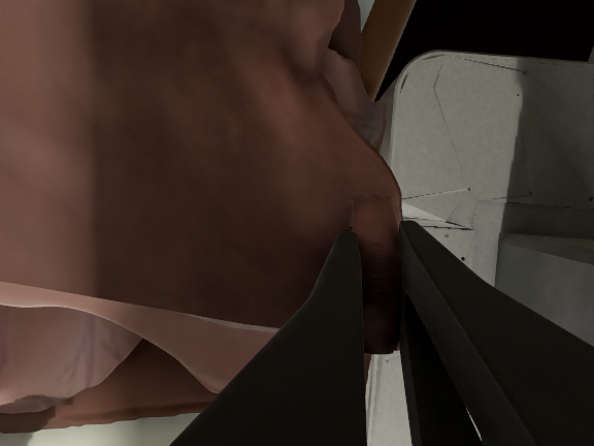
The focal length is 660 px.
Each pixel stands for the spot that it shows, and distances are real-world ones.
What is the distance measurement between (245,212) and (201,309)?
0.065 feet

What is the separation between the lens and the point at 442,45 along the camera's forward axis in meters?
0.933

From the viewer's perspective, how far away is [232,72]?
0.130 m

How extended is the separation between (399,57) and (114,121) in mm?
868

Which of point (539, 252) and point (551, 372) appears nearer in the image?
point (551, 372)

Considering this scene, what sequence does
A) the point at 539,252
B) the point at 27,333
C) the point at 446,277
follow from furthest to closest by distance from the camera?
the point at 539,252 > the point at 27,333 > the point at 446,277

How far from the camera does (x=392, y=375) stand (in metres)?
0.706

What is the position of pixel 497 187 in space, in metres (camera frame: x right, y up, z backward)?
(0.214, 0.038, -0.695)

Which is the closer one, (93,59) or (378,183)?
(93,59)

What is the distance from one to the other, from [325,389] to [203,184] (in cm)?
6.1

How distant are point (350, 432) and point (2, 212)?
2.87 inches

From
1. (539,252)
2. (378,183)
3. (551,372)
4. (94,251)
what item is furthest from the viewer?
(539,252)

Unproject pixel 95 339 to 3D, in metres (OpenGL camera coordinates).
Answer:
(-0.056, -0.032, -0.185)

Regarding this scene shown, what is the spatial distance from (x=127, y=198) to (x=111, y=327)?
0.265ft

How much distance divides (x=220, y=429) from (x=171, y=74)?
75 millimetres

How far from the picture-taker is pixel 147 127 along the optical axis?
0.116m

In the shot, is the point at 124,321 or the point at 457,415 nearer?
the point at 457,415

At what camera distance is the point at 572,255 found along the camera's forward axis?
0.512 meters

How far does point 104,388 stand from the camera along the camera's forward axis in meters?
0.188

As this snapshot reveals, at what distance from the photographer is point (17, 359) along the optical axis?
180mm

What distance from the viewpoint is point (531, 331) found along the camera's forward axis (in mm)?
76

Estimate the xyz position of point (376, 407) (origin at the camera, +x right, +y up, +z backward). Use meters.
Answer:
(0.086, -0.198, -0.706)

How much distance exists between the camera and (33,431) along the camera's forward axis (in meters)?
0.195
